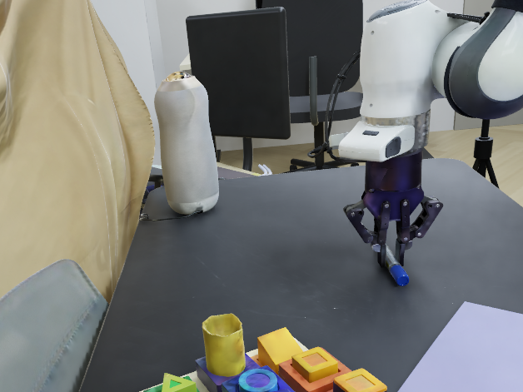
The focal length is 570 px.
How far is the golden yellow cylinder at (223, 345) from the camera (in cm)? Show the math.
Physical size ~ 6.7 cm
Opposite edges: (220, 314), (227, 376)
Apparent size = sqrt((227 - 220)**2 + (376 - 314)**2) = 62 px
Depth = focal length * physical size / apparent size = 570 * 6.7 / 62 = 61.6 cm
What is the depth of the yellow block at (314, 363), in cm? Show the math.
Physical size ~ 3.8 cm
Opposite edges: (296, 371), (332, 357)
Apparent size = sqrt((332 - 296)**2 + (371 - 357)**2) = 39 px
Depth = focal length * physical size / apparent size = 570 * 3.8 / 39 = 55.5 cm
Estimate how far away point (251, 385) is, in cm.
56.2
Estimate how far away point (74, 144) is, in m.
1.12
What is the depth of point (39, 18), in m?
1.11
